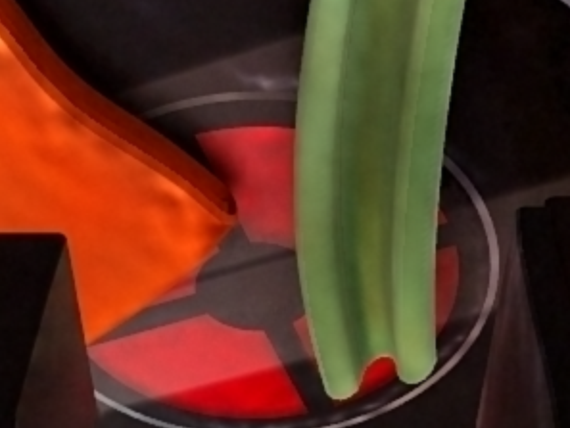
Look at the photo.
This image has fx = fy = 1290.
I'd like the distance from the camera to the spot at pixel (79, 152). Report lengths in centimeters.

14.0cm.

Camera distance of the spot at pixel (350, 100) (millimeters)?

137mm.

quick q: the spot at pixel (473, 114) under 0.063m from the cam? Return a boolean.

False

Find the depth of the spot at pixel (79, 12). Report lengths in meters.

0.137m.

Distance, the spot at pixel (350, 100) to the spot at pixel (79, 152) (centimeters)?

3.0cm.

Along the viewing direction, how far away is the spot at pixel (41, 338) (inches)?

3.1in.

